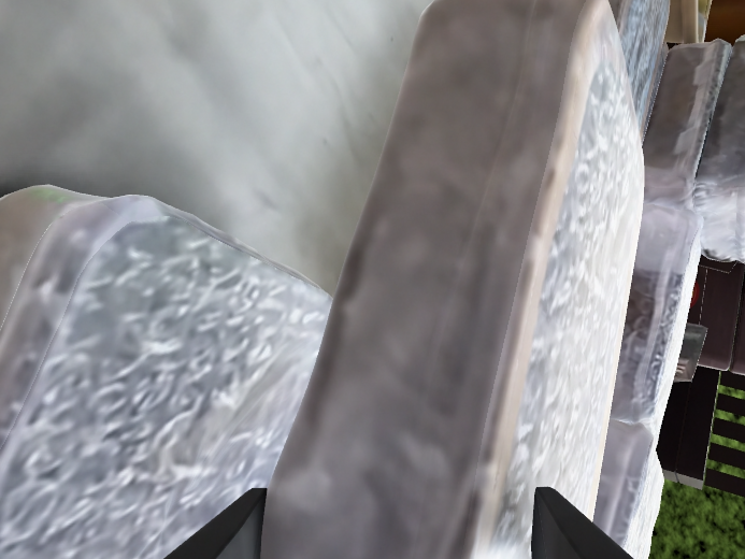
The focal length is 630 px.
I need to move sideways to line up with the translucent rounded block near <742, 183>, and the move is 203 mm to the right.
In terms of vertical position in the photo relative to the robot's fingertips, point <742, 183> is further up.
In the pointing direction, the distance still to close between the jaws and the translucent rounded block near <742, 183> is 288 mm.
